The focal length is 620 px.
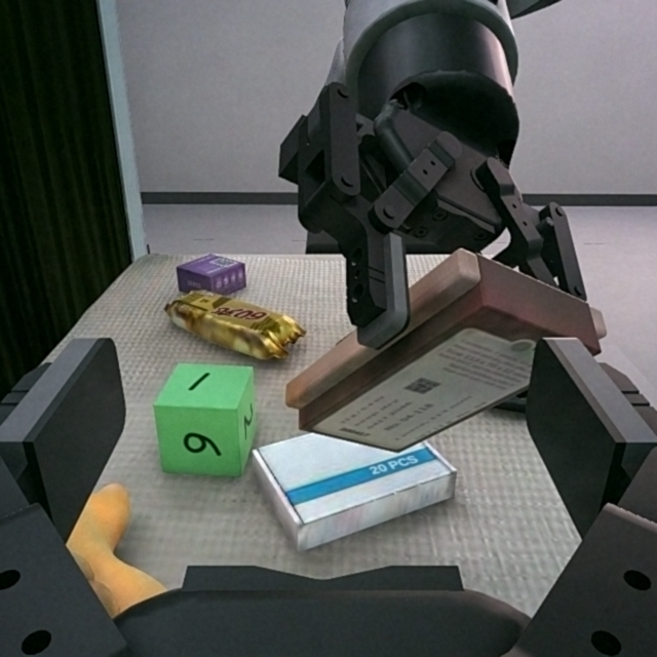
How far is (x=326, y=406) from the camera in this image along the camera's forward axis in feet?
0.829

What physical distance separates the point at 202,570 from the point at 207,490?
436 mm

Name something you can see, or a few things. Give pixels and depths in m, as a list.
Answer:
- small purple box (224, 269): 0.829 m
- green cube (201, 428): 0.482 m
- white box (389, 486): 0.454 m
- gold snack package (210, 316): 0.699 m

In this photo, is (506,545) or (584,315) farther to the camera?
(506,545)

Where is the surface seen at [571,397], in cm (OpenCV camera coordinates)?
(4.2, 1.2, 10.7)

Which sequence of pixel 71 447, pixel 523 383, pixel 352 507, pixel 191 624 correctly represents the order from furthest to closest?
pixel 352 507 → pixel 523 383 → pixel 71 447 → pixel 191 624

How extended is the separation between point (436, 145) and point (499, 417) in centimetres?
38.4

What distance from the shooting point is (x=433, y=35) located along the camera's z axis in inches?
10.84

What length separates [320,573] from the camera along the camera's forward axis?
0.414 metres

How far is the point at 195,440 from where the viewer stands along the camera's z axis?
0.488m

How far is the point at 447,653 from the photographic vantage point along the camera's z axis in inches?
2.36

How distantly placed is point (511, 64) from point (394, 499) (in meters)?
0.296

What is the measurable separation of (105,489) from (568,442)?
36.4 cm

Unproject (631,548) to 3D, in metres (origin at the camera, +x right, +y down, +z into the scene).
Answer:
(0.031, 0.023, 0.064)

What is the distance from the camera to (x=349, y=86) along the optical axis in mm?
320

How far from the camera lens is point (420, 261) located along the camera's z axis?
96.9cm

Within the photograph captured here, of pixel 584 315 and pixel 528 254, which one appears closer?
pixel 584 315

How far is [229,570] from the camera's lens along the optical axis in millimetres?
70
